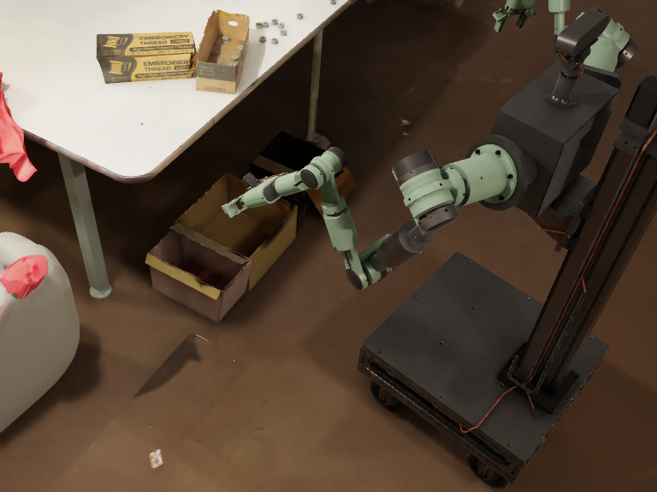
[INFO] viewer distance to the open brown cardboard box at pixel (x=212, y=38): 245 centimeters
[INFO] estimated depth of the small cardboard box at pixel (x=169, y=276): 276 centimeters
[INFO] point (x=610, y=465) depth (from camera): 253 centimeters
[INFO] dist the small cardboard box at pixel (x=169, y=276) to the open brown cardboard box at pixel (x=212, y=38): 85 centimeters
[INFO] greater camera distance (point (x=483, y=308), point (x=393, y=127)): point (x=393, y=127)
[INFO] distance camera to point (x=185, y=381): 263 centimeters
